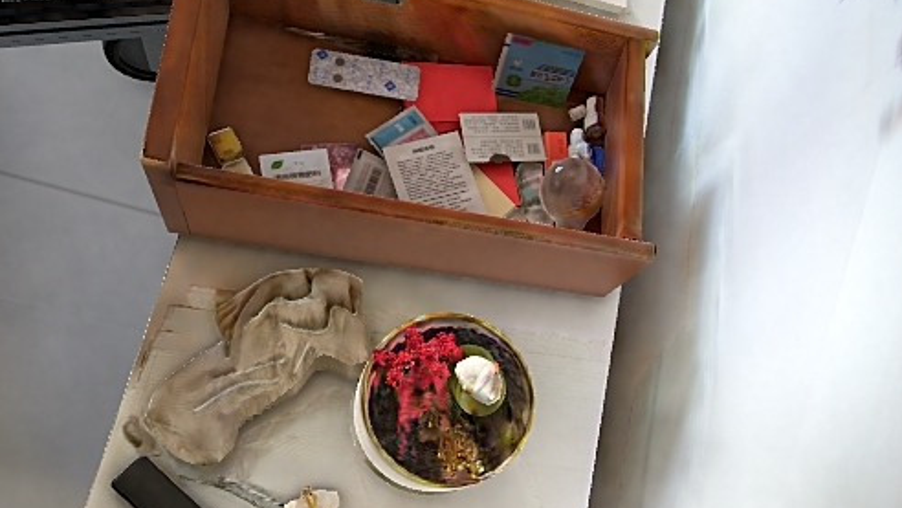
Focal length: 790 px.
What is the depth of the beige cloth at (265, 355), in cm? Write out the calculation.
Actual size: about 20.9 cm
Opposite edges: (150, 429), (360, 296)
Size in the image = sqrt((360 - 150)^2 + (429 - 296)^2) = 249 px
Depth = focal length * actual size / size in the image = 790 * 20.9 / 249 = 66.3 cm
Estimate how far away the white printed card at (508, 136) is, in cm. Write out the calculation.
Actual size: about 7.9 cm
Opposite edges: (464, 138), (540, 136)
Size in the image = sqrt((540 - 464)^2 + (138 - 136)^2) = 76 px
Depth = focal length * actual size / size in the image = 790 * 7.9 / 76 = 82.1 cm
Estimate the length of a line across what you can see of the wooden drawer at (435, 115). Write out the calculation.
Actual size: about 41.0 cm
Opposite edges: (161, 58), (643, 160)
Size in the image = sqrt((643 - 161)^2 + (160 - 58)^2) = 493 px
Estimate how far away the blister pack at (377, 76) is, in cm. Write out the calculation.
Actual size: about 10.7 cm
Opposite edges: (309, 65), (419, 84)
Size in the image = sqrt((419 - 309)^2 + (84 - 65)^2) = 112 px
Depth = focal length * actual size / size in the image = 790 * 10.7 / 112 = 75.5 cm
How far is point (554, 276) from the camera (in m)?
0.764
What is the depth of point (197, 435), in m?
0.667
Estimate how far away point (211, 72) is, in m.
0.709
